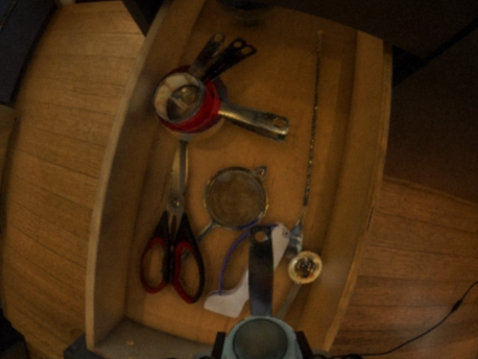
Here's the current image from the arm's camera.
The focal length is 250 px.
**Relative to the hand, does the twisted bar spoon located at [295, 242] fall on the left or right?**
right

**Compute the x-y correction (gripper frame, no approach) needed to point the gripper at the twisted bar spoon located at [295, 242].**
right by 4.8 centimetres; up by 5.9 centimetres

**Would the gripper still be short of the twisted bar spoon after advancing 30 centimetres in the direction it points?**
no

